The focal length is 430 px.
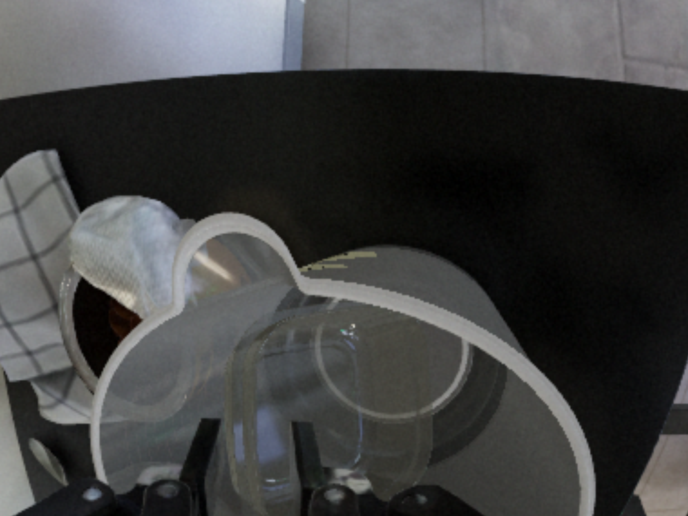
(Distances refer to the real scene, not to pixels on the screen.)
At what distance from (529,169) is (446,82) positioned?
52 mm

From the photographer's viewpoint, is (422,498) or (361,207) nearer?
(422,498)

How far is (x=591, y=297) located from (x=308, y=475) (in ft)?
0.46

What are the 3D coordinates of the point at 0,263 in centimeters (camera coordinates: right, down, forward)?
(-21.1, 1.2, 20.9)

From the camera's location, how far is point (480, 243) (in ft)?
0.60

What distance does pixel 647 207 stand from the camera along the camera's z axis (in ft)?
0.53

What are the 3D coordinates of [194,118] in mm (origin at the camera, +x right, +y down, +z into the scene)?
(-78, -73, 210)

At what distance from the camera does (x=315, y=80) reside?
0.19 m

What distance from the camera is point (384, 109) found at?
7.23 inches

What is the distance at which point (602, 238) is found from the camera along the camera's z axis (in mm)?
169

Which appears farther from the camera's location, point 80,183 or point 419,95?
point 80,183

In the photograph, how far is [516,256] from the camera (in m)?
0.18

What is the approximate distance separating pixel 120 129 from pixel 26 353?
0.16 meters

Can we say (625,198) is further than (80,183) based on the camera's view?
No

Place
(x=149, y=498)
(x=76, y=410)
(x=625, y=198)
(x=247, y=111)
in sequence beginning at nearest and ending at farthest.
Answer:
(x=149, y=498), (x=625, y=198), (x=247, y=111), (x=76, y=410)

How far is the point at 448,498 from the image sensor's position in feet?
0.31

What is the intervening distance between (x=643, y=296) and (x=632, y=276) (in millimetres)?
12

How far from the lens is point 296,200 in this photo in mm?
203

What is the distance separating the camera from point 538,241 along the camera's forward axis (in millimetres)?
177

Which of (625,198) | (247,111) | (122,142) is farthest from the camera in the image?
(122,142)

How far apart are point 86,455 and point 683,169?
0.44 meters

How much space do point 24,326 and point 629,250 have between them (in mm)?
331

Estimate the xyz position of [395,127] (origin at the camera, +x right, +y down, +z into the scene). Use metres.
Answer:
(0.024, -0.057, 0.184)
